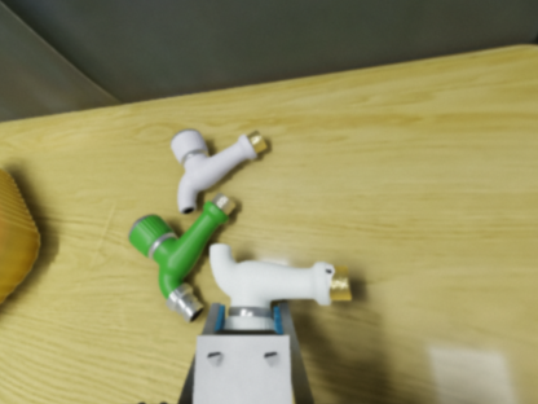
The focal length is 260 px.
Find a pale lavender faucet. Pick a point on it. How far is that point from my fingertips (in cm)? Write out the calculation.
Where the fingertips would meet: pixel (249, 320), depth ≈ 17.5 cm
Pale lavender faucet: pixel (204, 178), depth ≈ 25.5 cm
Ahead = object depth − fingertip depth = 25.5 − 17.5 = 8.0 cm
Right of the fingertips ≈ -4.5 cm
Down from the fingertips ≈ -9.6 cm
Straight-line distance = √(ahead² + right² + down²) = √(8.0² + (-4.5)² + (-9.6)²) = 13.3 cm
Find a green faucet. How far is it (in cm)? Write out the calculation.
Location: (186, 250)
Opposite edges: (128, 234), (199, 256)
Size in pixels = √((199 − 128)² + (256 − 234)²) = 74 px
True size ≈ 6.8 cm
Depth = focal length × true size / size in pixels = 260 × 6.8 / 74 = 23.9 cm
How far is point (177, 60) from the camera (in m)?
0.310
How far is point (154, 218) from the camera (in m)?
0.245
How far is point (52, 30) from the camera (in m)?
0.284
